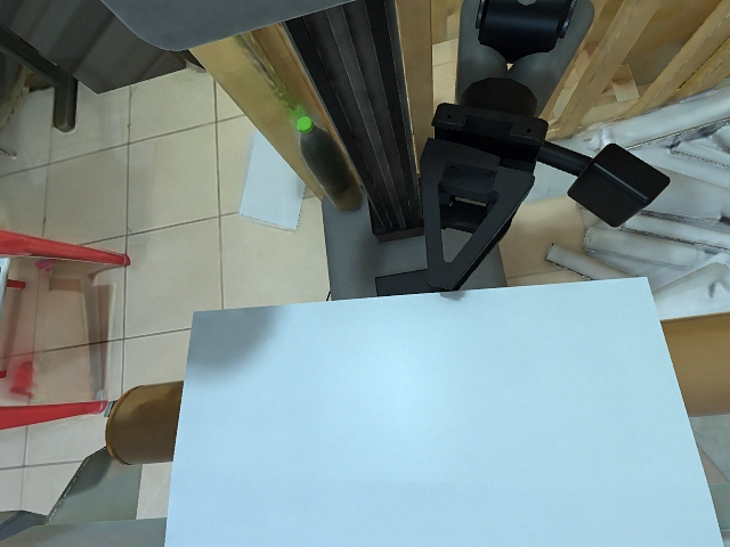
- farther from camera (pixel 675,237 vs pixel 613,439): Pixel 675,237.
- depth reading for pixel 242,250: 1240 mm.
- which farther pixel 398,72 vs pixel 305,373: Pixel 398,72.
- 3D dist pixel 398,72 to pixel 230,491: 409 mm.
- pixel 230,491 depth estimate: 230 mm.
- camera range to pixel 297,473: 223 mm.
